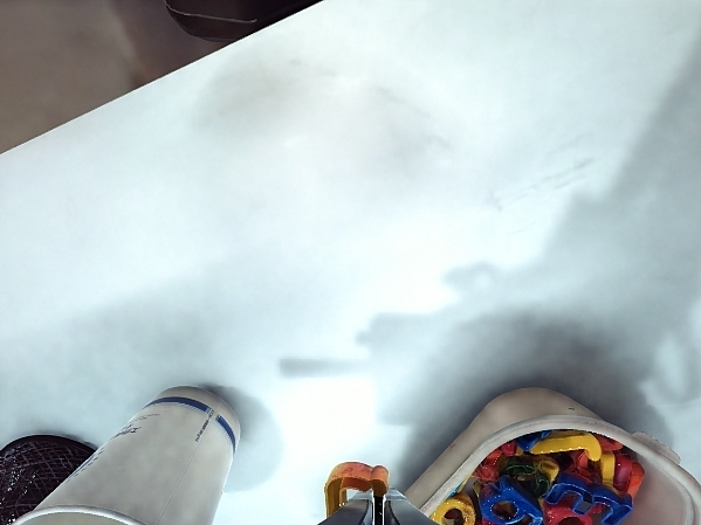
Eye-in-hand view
Input: What is the depth value of the green letter at (519, 463)?
Output: about 206 mm
Input: The blue letter at (584, 491) — how far ahead of the fingertips along the approach axis?
Output: about 57 mm
Input: Would you say the blue letter at (584, 491) is left or right of the gripper?
Output: right
